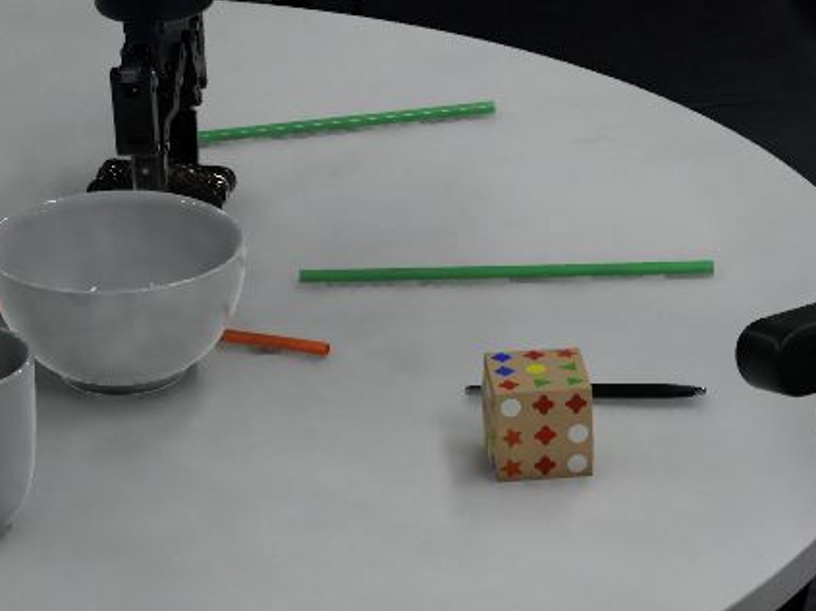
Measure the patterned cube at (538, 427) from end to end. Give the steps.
Physical size: about 7.3 cm
Opposite edges: (534, 350), (541, 479)
Apparent size = sqrt((541 - 534)^2 + (479 - 350)^2) = 129 px
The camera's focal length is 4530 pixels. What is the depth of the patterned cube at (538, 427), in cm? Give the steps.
Depth = focal length * physical size / apparent size = 4530 * 7.3 / 129 = 256.3 cm
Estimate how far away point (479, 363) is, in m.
2.616
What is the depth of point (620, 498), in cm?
244.8
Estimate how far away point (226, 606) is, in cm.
235.1
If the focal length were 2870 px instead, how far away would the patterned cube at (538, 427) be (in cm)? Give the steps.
Depth = focal length * physical size / apparent size = 2870 * 7.3 / 129 = 162.4 cm
